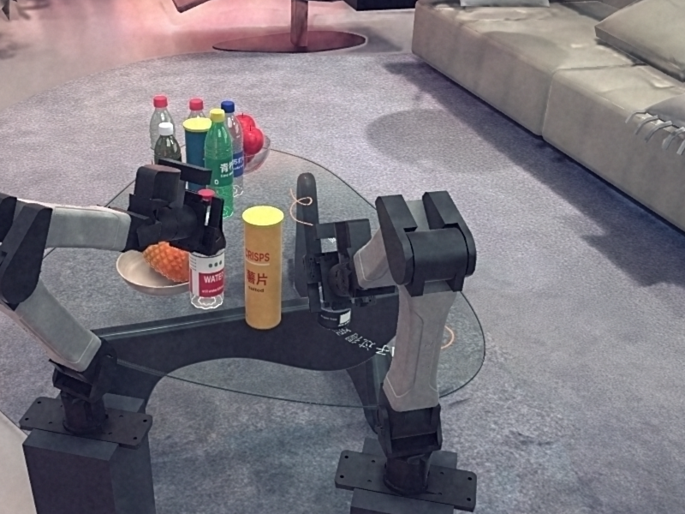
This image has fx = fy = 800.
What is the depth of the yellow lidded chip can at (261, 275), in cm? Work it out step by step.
Physical size: about 6.5 cm
Endpoints: (244, 275), (281, 275)
Apparent size = 281 - 244 = 37 px
Distance from the camera = focal length * physical size / apparent size = 800 * 6.5 / 37 = 140.5 cm
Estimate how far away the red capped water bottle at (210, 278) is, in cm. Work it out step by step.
Physical size: about 6.3 cm
Endpoints: (189, 278), (224, 278)
Apparent size = 224 - 189 = 35 px
Distance from the camera = focal length * physical size / apparent size = 800 * 6.3 / 35 = 144.0 cm
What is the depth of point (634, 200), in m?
2.779
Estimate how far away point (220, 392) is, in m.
1.877
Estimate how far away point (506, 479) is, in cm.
165.5
